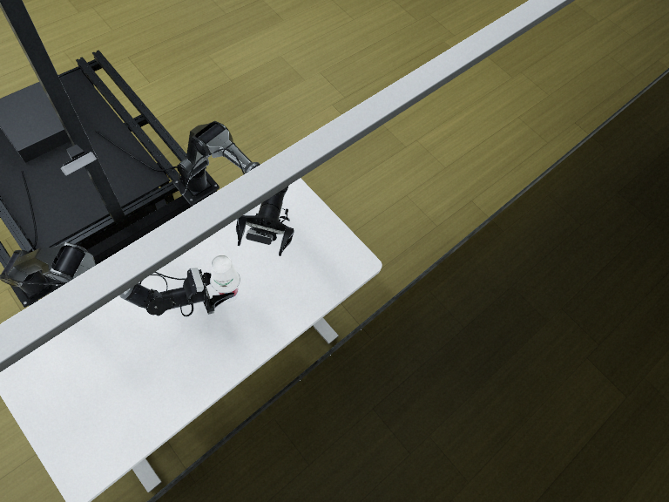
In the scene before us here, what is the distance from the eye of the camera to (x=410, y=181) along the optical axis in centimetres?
298.3

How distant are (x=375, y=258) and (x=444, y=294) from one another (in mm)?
924

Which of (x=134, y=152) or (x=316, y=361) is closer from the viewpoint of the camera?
(x=134, y=152)

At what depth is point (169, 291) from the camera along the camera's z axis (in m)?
1.528

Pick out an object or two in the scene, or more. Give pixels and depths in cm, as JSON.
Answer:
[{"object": "white paper cup", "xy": [226, 275], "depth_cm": 146.7}]

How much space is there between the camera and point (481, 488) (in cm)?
227.6

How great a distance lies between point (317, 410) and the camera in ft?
7.704

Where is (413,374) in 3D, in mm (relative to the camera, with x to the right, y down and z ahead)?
(375, 586, 2474)

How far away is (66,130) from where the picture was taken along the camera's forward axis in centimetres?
139.0

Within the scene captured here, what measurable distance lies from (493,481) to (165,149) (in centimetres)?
235.5

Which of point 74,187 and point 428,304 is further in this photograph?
point 428,304

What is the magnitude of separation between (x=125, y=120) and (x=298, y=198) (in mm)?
741

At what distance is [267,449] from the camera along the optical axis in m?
2.252

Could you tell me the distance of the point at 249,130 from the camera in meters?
3.022

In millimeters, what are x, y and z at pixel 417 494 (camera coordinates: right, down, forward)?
(357, 1046, 2236)

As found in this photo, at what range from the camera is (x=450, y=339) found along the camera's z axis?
257.5cm

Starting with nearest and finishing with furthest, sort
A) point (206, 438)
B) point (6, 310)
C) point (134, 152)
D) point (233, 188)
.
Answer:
point (233, 188) → point (134, 152) → point (206, 438) → point (6, 310)

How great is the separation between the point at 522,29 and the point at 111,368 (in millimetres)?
1442
